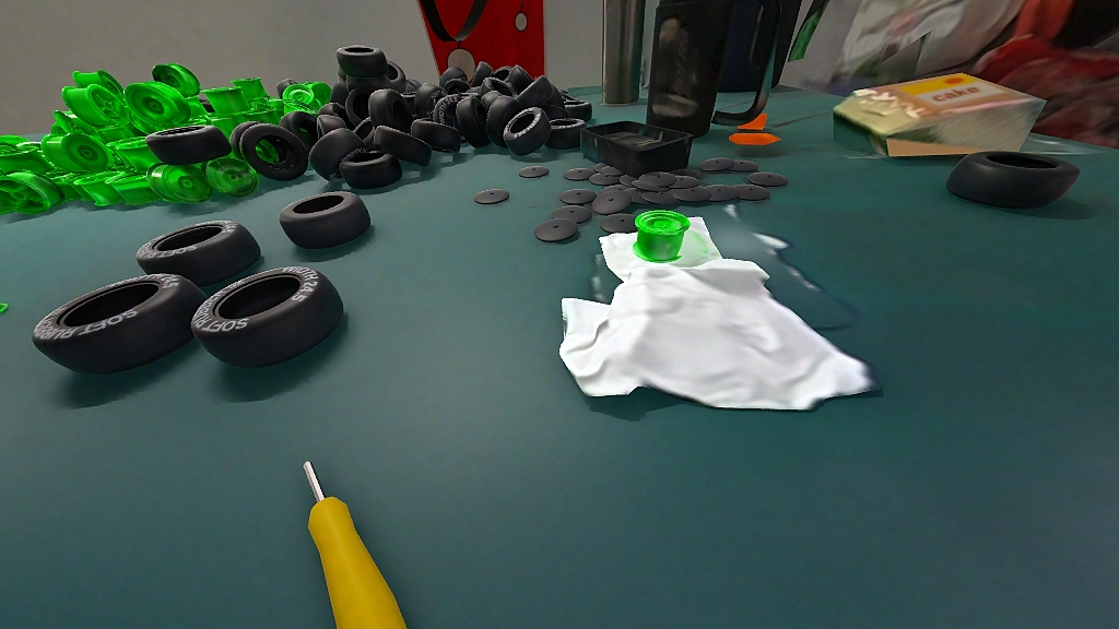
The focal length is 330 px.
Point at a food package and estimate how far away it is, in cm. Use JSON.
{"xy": [957, 103], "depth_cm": 25.8}
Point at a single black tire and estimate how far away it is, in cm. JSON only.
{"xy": [973, 181], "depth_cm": 20.4}
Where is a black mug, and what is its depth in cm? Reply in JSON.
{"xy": [698, 27], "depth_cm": 29.5}
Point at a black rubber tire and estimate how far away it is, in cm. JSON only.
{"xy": [155, 319], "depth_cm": 13.7}
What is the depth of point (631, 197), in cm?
23.1
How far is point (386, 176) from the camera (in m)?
0.292
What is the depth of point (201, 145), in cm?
27.1
